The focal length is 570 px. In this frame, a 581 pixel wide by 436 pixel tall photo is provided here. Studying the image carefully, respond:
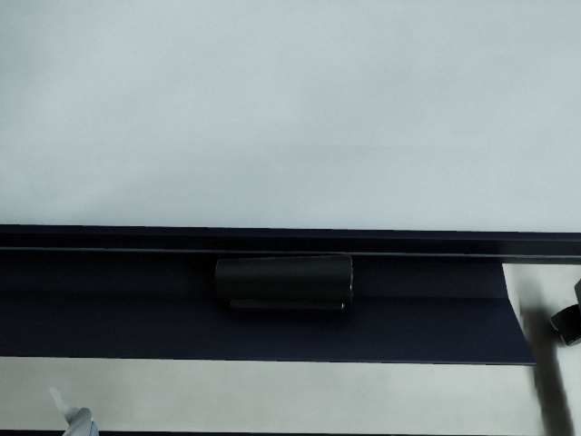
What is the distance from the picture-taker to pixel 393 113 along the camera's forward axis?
0.12 metres

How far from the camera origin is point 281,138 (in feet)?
0.42

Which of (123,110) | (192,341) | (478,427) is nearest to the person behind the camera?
(123,110)

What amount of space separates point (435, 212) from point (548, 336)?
2.578ft

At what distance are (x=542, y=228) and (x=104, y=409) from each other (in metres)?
0.76

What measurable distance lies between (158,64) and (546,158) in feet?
0.29

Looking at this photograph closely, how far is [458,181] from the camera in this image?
0.458 ft

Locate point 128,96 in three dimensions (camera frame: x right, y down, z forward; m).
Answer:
(-0.033, -0.025, 0.116)

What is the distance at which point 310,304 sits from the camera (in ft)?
0.51

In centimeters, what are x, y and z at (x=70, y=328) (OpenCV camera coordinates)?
(-5.9, 3.0, 15.4)

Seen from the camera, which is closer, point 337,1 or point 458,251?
point 337,1

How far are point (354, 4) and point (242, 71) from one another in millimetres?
25

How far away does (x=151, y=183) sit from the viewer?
0.14m

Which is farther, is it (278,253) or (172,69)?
(278,253)

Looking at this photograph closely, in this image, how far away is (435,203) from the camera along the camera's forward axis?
0.486 ft

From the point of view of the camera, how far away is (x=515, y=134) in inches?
4.90

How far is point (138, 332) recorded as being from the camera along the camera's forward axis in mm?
153

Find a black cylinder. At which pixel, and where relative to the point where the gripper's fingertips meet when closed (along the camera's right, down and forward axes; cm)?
[260, 274], offset (0.1, -2.8, 5.3)
